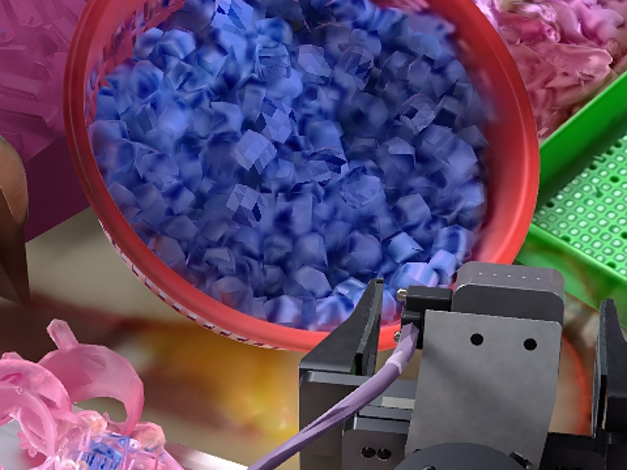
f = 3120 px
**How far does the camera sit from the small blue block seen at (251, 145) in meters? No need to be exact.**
Close to 1.5 m.

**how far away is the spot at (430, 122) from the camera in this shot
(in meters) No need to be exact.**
I'd estimate 1.5 m.

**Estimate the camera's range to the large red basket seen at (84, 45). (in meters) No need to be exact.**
Around 1.4 m.

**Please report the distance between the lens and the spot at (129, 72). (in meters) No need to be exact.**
Depth: 1.5 m.

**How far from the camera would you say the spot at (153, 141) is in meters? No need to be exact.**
Depth: 1.5 m.

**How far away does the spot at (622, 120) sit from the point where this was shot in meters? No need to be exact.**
Estimated at 1.6 m.

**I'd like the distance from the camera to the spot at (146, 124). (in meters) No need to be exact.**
Approximately 1.5 m.

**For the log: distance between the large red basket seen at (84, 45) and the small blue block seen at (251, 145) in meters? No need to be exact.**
Straight line: 0.1 m.

